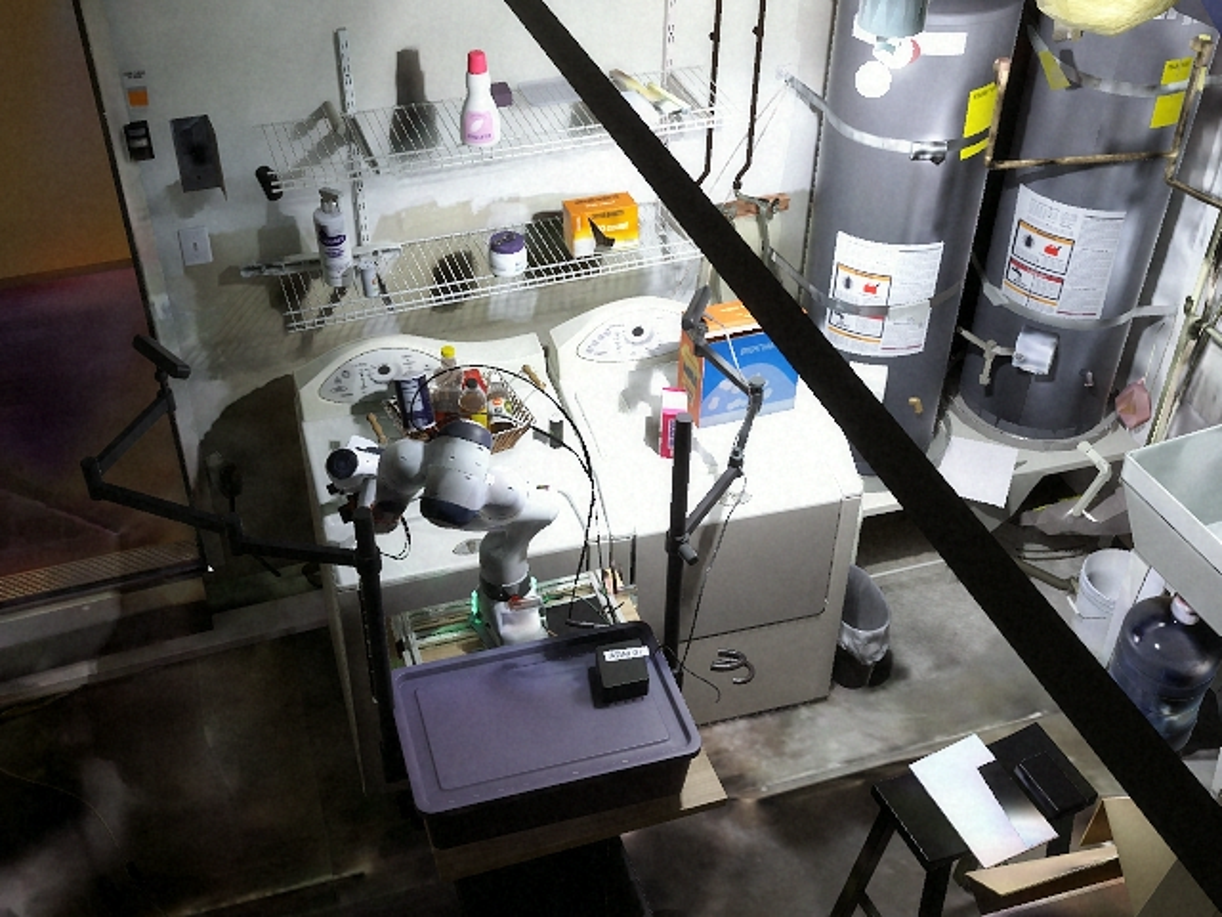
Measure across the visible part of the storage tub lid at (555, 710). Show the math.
True size ≈ 58.7 cm
Edge pixels: (401, 747), (675, 683)
Size in the image = √((675 - 401)² + (747 - 683)²) = 281 px
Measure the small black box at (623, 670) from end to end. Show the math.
True size ≈ 12.7 cm
Edge pixels: (618, 642), (629, 698)
Size in the image = √((629 - 618)² + (698 - 642)²) = 57 px
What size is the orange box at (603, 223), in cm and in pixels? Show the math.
True size ≈ 20.0 cm
Edge pixels: (563, 230), (637, 218)
Size in the image = √((637 - 563)² + (230 - 218)²) = 75 px
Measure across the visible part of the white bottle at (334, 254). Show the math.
True size ≈ 20.5 cm
Edge pixels: (327, 210), (340, 286)
Size in the image = √((340 - 327)² + (286 - 210)²) = 77 px
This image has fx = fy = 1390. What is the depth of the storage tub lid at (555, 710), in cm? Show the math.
Depth = focal length · true size / size in the image = 1390 · 58.7 / 281 = 290.4 cm
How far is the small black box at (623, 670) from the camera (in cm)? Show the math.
Depth = focal length · true size / size in the image = 1390 · 12.7 / 57 = 309.7 cm
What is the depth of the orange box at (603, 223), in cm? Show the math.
Depth = focal length · true size / size in the image = 1390 · 20.0 / 75 = 370.7 cm
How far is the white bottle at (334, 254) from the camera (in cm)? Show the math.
Depth = focal length · true size / size in the image = 1390 · 20.5 / 77 = 370.1 cm
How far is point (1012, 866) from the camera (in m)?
2.761
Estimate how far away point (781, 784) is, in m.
3.886
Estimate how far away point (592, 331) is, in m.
3.785
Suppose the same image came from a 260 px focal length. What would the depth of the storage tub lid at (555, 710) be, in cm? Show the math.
Depth = focal length · true size / size in the image = 260 · 58.7 / 281 = 54.3 cm
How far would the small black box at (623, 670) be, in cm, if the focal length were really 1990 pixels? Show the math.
Depth = focal length · true size / size in the image = 1990 · 12.7 / 57 = 443.4 cm
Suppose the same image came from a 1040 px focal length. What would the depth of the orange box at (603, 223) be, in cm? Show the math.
Depth = focal length · true size / size in the image = 1040 · 20.0 / 75 = 277.3 cm
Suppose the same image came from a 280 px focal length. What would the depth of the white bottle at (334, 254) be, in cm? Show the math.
Depth = focal length · true size / size in the image = 280 · 20.5 / 77 = 74.5 cm
